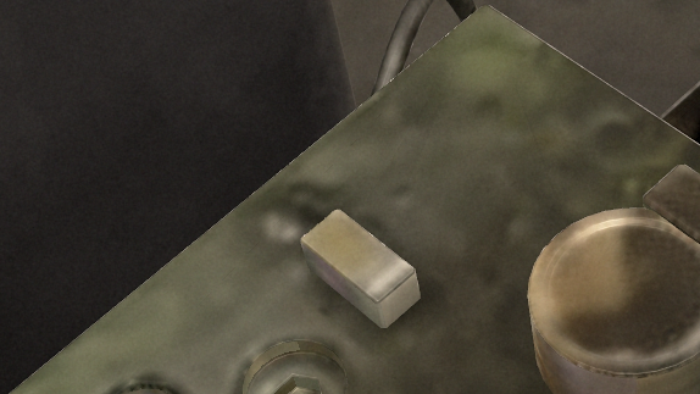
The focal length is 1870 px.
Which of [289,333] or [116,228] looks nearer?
[289,333]

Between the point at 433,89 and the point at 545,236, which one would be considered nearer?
the point at 545,236

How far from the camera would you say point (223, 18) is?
493mm

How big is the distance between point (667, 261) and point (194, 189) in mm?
281

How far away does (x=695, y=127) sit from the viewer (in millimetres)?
408

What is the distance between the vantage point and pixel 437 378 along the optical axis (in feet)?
0.958

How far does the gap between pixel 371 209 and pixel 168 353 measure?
0.138ft

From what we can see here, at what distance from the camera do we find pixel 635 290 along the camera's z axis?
0.255 m

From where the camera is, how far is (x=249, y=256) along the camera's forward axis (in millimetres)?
312

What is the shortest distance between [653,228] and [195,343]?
3.24 inches

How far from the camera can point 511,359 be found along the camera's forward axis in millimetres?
292

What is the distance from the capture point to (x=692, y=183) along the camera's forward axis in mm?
262

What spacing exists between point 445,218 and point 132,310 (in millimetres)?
54

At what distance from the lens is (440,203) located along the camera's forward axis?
1.027 ft

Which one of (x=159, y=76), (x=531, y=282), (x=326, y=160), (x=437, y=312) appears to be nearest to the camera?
(x=531, y=282)

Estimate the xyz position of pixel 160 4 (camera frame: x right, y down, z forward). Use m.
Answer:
(-0.048, -0.049, 0.473)

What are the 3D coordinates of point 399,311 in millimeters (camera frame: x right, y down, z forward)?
(8, 18, 298)
